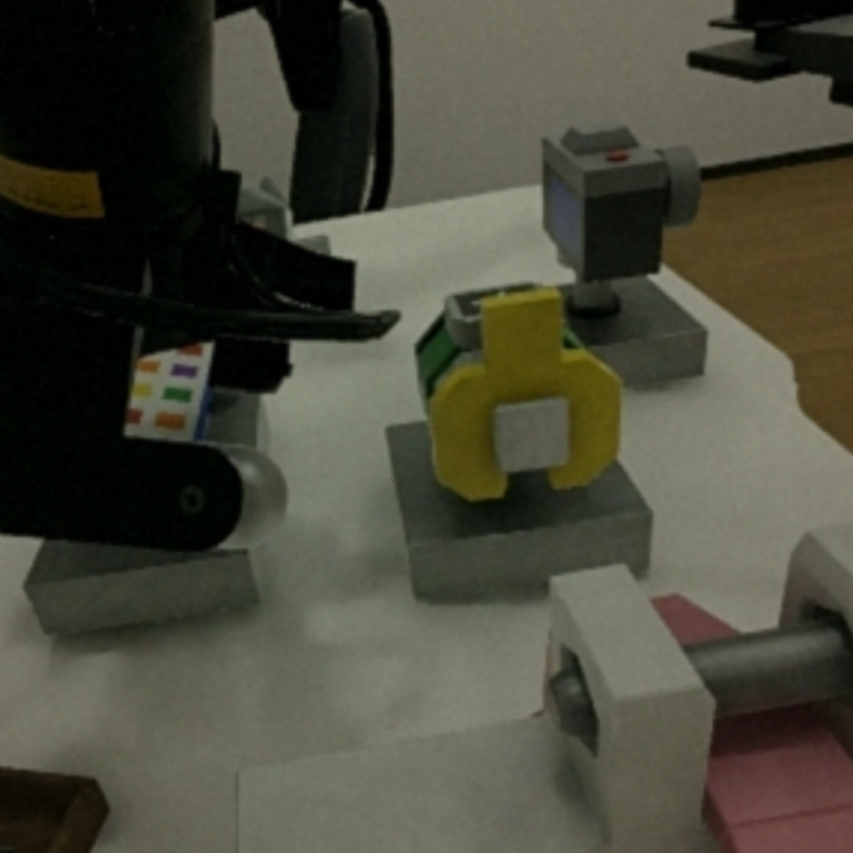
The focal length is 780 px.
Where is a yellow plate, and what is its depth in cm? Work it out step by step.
Pixel: (586, 386)
Endpoints: (430, 405), (619, 379)
Size in the image = sqrt((619 - 430)^2 + (405 - 379)^2) = 191 px
Real size: about 5.7 cm
Depth = focal length * real size / size in the image = 780 * 5.7 / 191 = 23.3 cm
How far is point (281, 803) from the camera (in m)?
0.095
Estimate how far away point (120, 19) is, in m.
0.128
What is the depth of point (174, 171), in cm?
16.9
